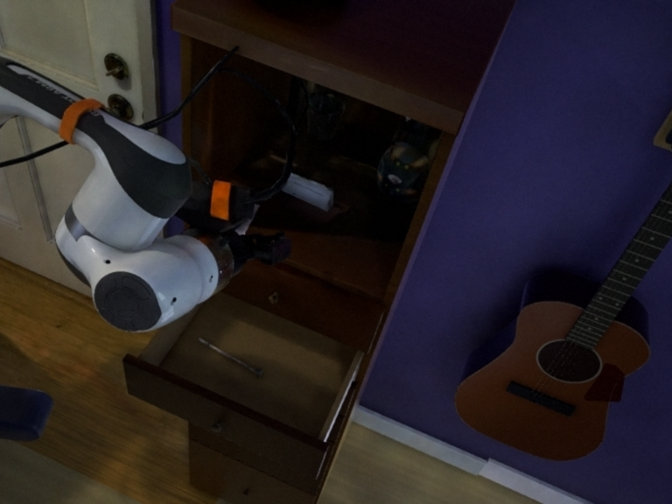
how far away is the spot at (407, 206) from the camera in this shot
Give it in centimeters. A rough figure will do. The spot at (407, 206) sits 116 centimetres from the camera.
In this picture, how far from the camera is the acoustic guitar at (562, 371), in centimeters? A rough figure will do. The depth at the acoustic guitar at (562, 371) is 135 centimetres.
Checking: how far is the white folded card at (320, 197) from the acoustic guitar at (562, 371), in centimeters? A rough figure will do. Between the white folded card at (320, 197) and the acoustic guitar at (562, 371), the distance is 66 centimetres.
Compute the depth of the white folded card at (320, 197) in camera coordinates. Give it in centimeters. A rough figure will do. The camera sees the white folded card at (320, 197) at a depth of 111 centimetres.
